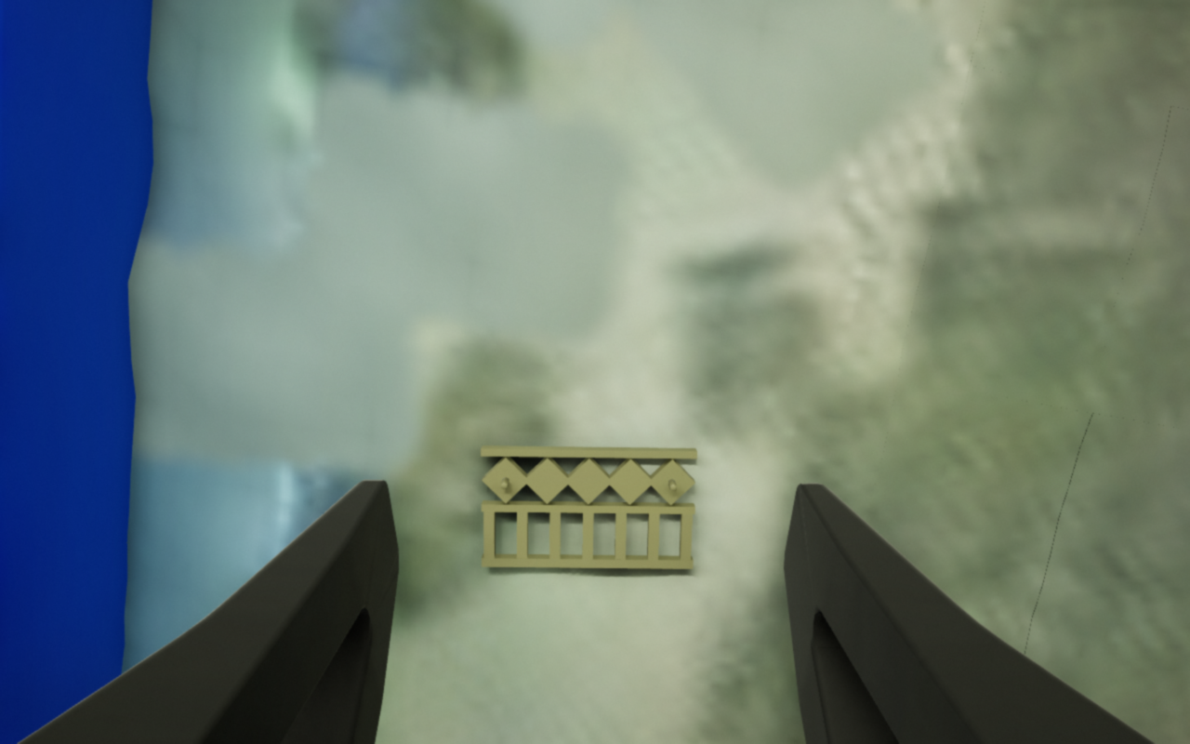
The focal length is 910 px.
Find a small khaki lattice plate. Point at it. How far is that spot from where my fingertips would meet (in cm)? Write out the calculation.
Where the fingertips would meet: at (592, 519), depth ≈ 11.1 cm
Small khaki lattice plate: at (542, 480), depth ≈ 11.9 cm
Ahead = object depth − fingertip depth = 11.9 − 11.1 = 0.8 cm
Right of the fingertips ≈ -0.6 cm
Down from the fingertips ≈ -0.4 cm
Total distance = √(ahead² + right² + down²) = √(0.8² + (-0.6)² + (-0.4)²) = 1.1 cm
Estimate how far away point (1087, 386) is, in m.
0.12
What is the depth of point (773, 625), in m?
0.13
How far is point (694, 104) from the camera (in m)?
0.11
